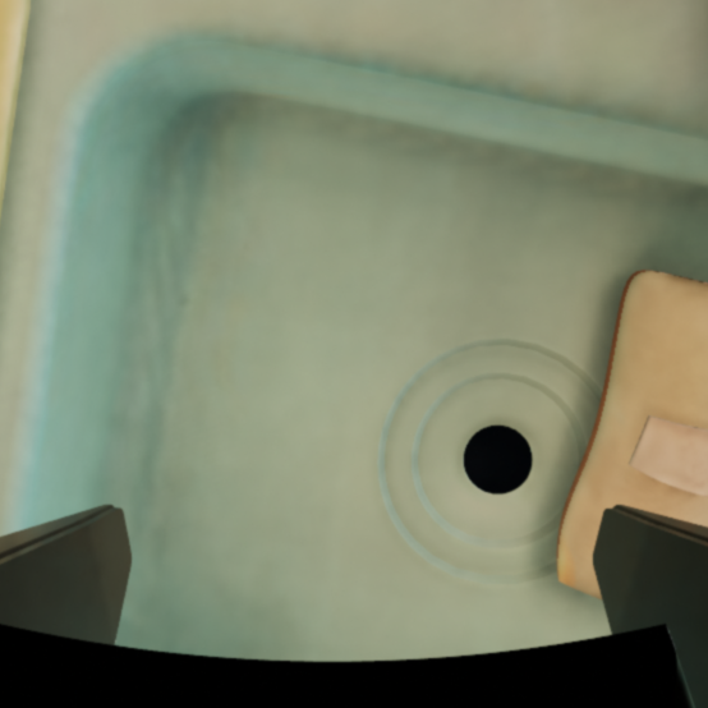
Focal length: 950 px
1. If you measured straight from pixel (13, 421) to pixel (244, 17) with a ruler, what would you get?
Around 8.5 cm.
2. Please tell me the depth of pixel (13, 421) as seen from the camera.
I'd say 17.5 cm.
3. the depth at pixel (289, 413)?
Roughly 23.7 cm.
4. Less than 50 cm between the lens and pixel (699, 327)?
Yep
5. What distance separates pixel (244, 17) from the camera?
That's 16.2 cm.
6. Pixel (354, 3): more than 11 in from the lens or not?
Nope
